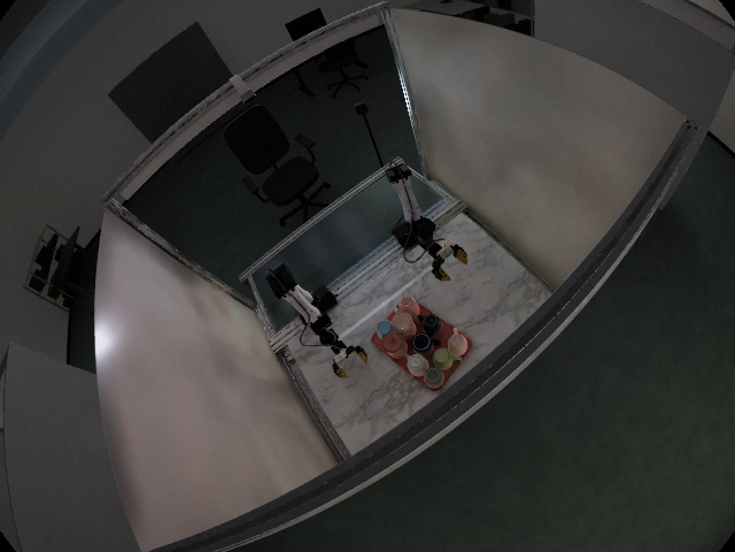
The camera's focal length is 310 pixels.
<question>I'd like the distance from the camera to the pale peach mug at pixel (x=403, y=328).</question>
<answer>3.9 feet</answer>
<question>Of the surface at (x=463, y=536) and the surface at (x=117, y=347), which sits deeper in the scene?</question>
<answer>the surface at (x=463, y=536)</answer>
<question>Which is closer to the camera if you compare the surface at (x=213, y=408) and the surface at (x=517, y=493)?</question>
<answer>the surface at (x=213, y=408)</answer>
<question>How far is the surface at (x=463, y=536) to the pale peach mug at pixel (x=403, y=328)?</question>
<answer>5.0 feet</answer>
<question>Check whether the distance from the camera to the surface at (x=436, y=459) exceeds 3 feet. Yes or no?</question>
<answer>yes</answer>
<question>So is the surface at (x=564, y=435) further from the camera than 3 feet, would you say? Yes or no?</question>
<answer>yes</answer>
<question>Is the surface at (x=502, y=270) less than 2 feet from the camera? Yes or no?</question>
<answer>no</answer>
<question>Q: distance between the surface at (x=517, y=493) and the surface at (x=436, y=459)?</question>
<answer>1.9 feet</answer>
